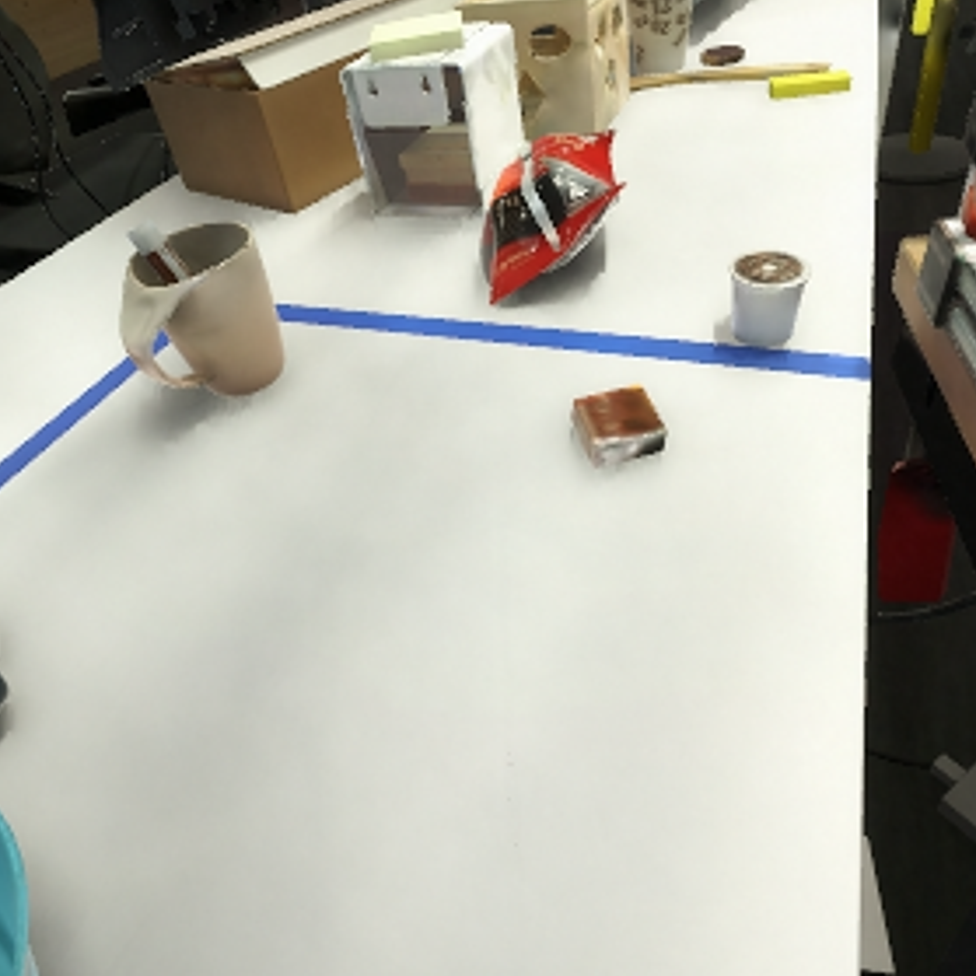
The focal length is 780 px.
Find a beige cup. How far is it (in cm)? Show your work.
Location: (225, 309)
Opposite edges: (175, 231), (215, 391)
Apparent size = √((215 − 175)² + (391 − 231)²) = 165 px
Physical size ≈ 11.0 cm
Depth = focal length × physical size ÷ apparent size = 780 × 11.0 ÷ 165 = 52.0 cm
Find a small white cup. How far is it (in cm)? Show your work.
Location: (771, 306)
Opposite edges: (769, 249), (769, 346)
Apparent size = 346 − 249 = 97 px
Physical size ≈ 6.1 cm
Depth = focal length × physical size ÷ apparent size = 780 × 6.1 ÷ 97 = 49.1 cm
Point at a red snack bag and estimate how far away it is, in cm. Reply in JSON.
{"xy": [536, 225], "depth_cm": 56.6}
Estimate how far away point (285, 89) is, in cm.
72.7
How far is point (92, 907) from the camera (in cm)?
28.6
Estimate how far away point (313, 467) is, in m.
0.47
